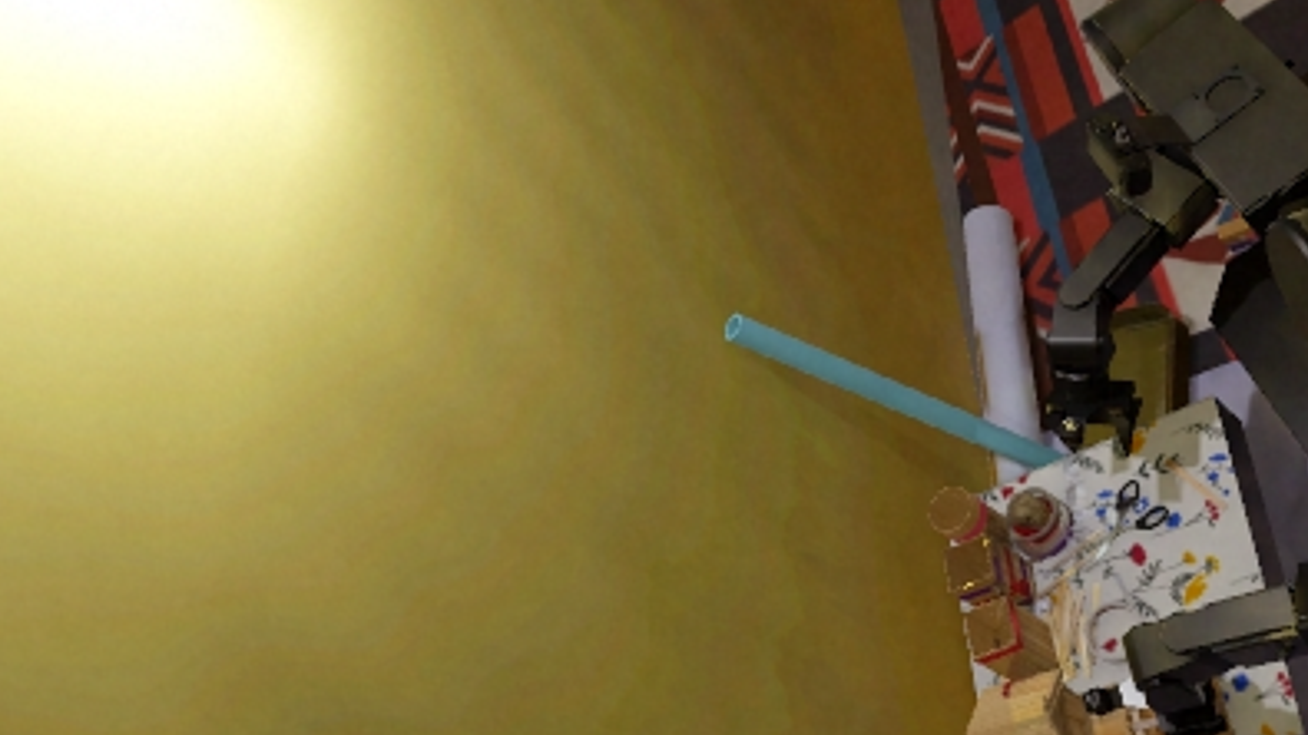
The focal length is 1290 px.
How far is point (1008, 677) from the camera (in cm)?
176.0
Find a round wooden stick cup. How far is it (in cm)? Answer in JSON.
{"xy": [952, 521], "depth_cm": 192.6}
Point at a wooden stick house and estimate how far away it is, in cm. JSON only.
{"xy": [1051, 720], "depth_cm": 158.3}
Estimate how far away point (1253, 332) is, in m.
1.71
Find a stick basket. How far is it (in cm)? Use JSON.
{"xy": [971, 561], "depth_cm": 187.2}
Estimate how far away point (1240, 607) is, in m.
1.35
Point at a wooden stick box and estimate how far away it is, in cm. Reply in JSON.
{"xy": [1008, 657], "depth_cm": 171.8}
